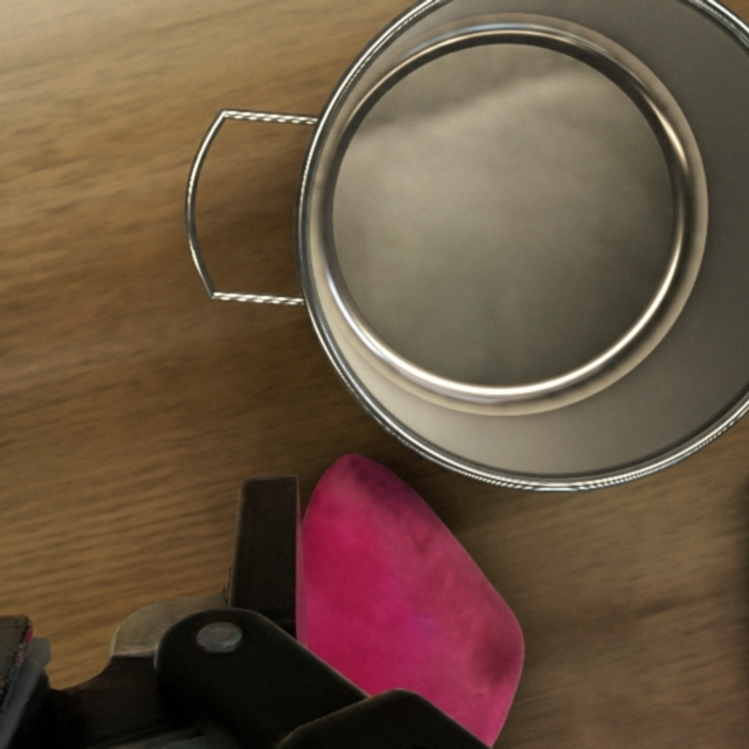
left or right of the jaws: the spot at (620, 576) Right.
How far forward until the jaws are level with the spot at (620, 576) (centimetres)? About 11.5 cm.
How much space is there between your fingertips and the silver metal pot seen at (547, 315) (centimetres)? About 12.8 cm.
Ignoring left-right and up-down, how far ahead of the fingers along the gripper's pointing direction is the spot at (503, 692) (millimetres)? About 77 mm.
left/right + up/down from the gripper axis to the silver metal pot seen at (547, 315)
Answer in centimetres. Right by 2.3 cm; down by 1.2 cm.
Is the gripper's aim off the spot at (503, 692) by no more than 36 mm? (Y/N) N.
